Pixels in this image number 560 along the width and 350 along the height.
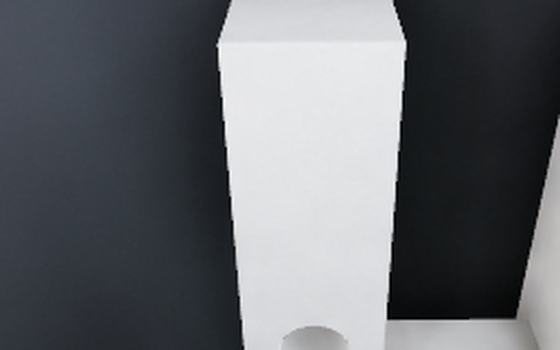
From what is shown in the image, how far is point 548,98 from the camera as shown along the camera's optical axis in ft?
0.45

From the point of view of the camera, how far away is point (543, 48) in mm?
129

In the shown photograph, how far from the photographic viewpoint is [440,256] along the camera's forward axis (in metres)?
0.16

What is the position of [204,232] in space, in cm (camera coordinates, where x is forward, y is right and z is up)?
(16.2, -1.8, -1.4)

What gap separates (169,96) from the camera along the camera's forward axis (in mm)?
140

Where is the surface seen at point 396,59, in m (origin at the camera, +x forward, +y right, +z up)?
(0.099, 0.019, 0.019)

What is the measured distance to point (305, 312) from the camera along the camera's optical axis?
13.3cm

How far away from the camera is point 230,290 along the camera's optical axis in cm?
17.4

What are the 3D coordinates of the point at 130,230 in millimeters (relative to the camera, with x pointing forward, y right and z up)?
(163, -37, -13)

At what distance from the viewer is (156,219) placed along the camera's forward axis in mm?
160

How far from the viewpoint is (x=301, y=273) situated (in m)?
0.13

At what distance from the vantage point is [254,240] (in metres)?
0.12
